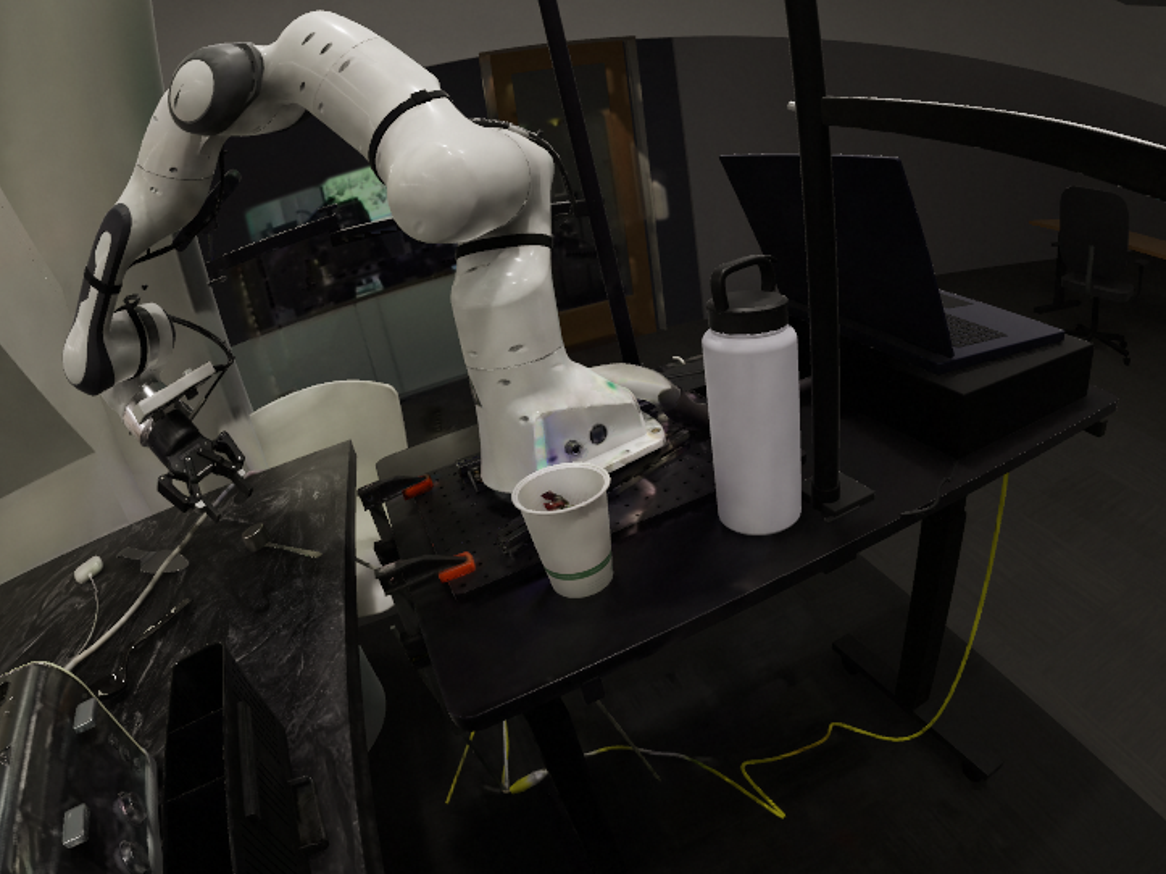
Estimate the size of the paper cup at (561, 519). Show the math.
Real size ~ 12.8 cm
Opposite edges: (559, 464), (564, 596)
Size in pixels = sqrt((564 - 559)**2 + (596 - 464)**2) = 132 px
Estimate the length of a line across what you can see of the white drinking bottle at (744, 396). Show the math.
Real size ~ 8.8 cm
Opposite edges: (708, 400), (799, 391)
Size in pixels = sqrt((799 - 708)**2 + (400 - 391)**2) = 91 px
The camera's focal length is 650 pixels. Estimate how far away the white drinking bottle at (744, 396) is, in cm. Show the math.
Depth = focal length * real size / size in pixels = 650 * 8.8 / 91 = 62.9 cm
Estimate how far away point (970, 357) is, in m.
0.75
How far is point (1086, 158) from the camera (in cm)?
24.3
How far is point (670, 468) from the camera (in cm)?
78.7
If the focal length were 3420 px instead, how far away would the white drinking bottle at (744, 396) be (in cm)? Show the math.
Depth = focal length * real size / size in pixels = 3420 * 8.8 / 91 = 330.7 cm
